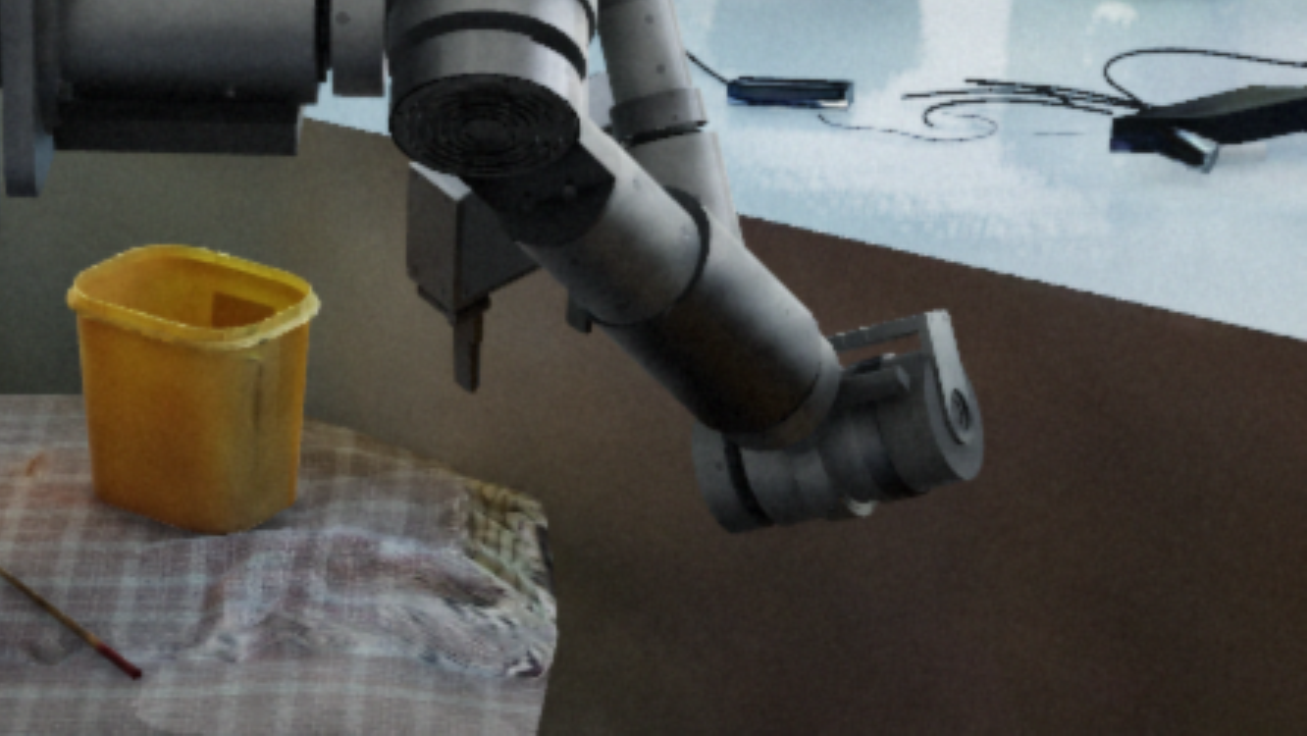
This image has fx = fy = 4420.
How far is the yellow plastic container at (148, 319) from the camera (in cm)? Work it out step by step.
Real span ≈ 18.6 cm
Edge pixels: (168, 523), (198, 247)
Span in pixels = √((198 - 168)² + (523 - 247)²) = 278 px
Distance from the camera = focal length × real span / span in pixels = 4420 × 18.6 / 278 = 295.7 cm
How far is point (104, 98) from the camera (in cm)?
217.1
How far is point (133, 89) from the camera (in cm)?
215.7
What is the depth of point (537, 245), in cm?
217.3
